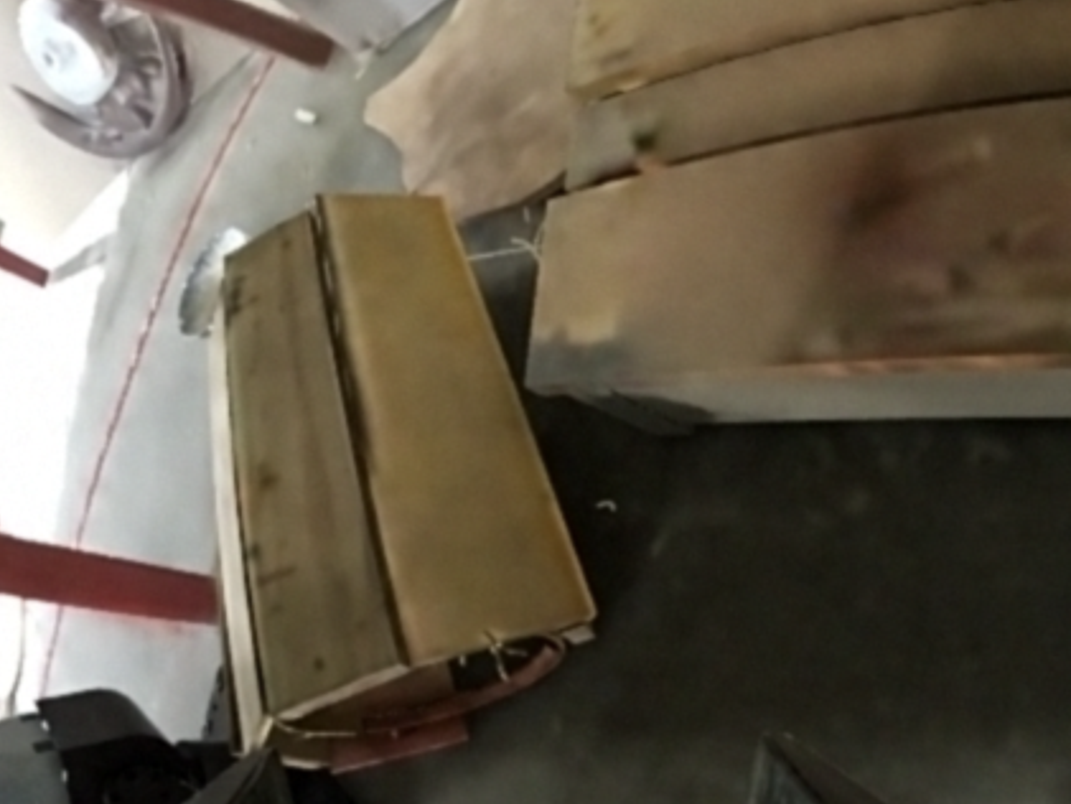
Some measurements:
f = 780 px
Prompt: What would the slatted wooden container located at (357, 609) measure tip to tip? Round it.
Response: About 26 cm

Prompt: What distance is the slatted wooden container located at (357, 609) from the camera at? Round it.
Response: About 24 cm

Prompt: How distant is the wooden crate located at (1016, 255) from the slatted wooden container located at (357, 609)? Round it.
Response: About 21 cm

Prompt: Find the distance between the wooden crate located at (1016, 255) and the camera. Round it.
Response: About 15 cm

